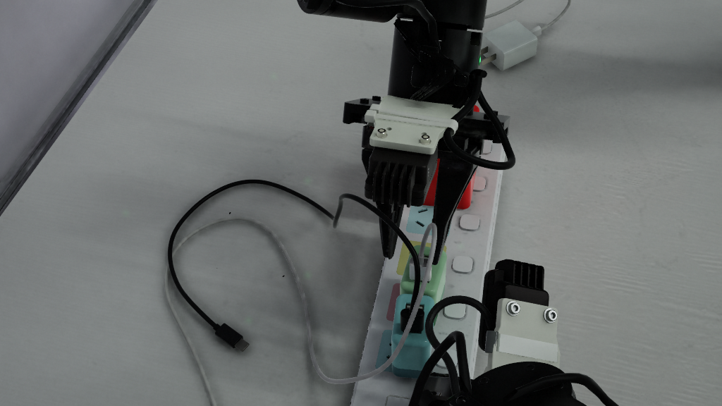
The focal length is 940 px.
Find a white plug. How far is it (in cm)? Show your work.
Position in the image: (509, 47)
Edges: (484, 56), (532, 33)
Span in pixels = sqrt((532 - 484)^2 + (56 - 33)^2) = 53 px
True span ≈ 5.0 cm
Distance from the camera = focal length * true span / span in pixels = 940 * 5.0 / 53 = 88.7 cm
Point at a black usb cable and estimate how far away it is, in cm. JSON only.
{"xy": [221, 333], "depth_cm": 70.6}
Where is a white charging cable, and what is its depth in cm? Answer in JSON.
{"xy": [428, 231], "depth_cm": 60.9}
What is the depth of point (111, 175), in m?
0.831
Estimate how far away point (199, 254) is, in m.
0.767
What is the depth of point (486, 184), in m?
0.765
